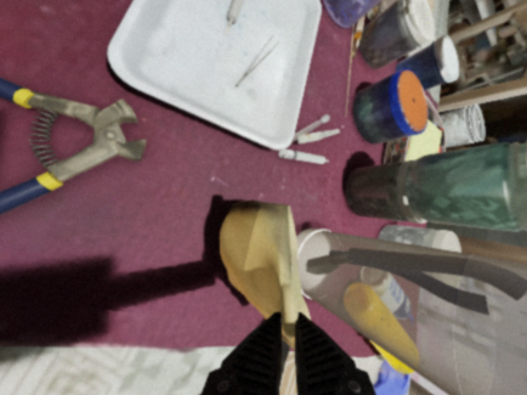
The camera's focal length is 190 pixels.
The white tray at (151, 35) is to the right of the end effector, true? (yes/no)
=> No.
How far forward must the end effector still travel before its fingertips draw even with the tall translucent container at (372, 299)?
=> Approximately 4.5 cm.
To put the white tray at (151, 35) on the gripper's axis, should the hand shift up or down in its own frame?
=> Up.
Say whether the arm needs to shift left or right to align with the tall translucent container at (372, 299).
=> Right.
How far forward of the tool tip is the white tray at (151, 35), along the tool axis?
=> Approximately 5.9 cm.
